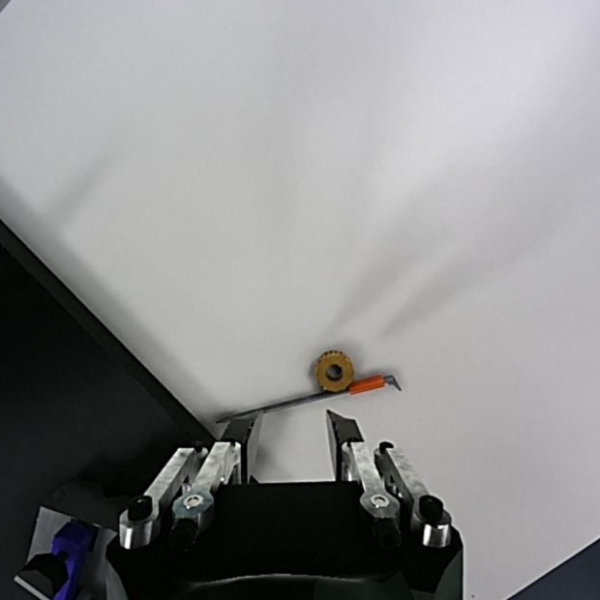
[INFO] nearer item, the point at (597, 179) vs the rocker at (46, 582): The rocker at (46, 582).
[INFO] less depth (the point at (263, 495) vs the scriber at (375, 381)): The point at (263, 495).
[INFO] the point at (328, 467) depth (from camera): 10 inches.
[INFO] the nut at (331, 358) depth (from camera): 9 inches.
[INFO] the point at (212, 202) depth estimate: 9 inches.
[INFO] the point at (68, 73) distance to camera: 9 inches.
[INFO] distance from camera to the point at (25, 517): 10 inches.
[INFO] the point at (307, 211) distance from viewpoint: 9 inches.
